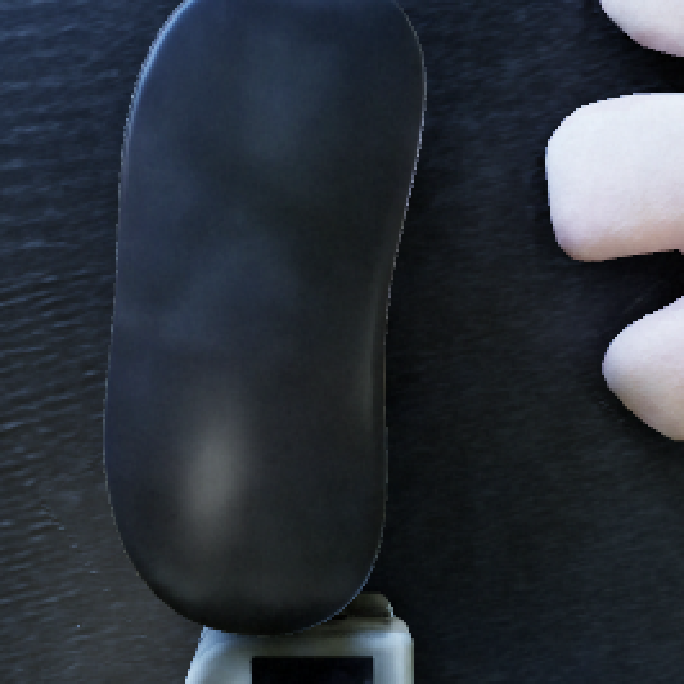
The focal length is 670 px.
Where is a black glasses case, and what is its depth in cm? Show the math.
Position in the image: (217, 294)
Edges: (115, 284), (387, 310)
Span in pixels = √((387 − 115)² + (310 − 284)²) = 273 px
Actual span ≈ 6.5 cm
Distance = focal length × actual span ÷ span in pixels = 670 × 6.5 ÷ 273 = 16.0 cm
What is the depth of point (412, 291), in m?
0.202
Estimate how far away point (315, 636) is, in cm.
17.6
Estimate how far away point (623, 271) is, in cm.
20.2
